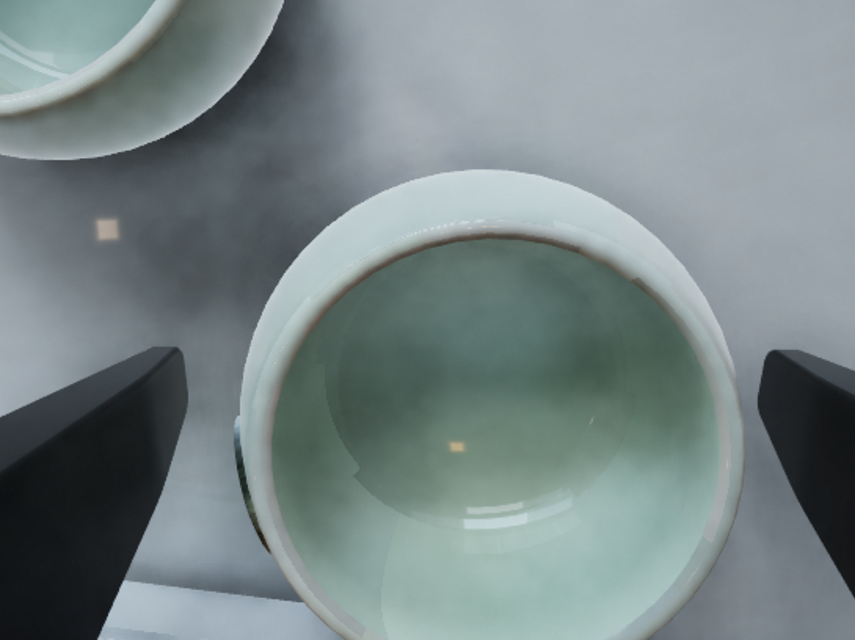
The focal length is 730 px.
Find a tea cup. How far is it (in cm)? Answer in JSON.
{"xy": [527, 421], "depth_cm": 12.1}
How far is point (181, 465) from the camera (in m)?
0.128
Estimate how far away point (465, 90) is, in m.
0.119
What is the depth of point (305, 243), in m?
0.123
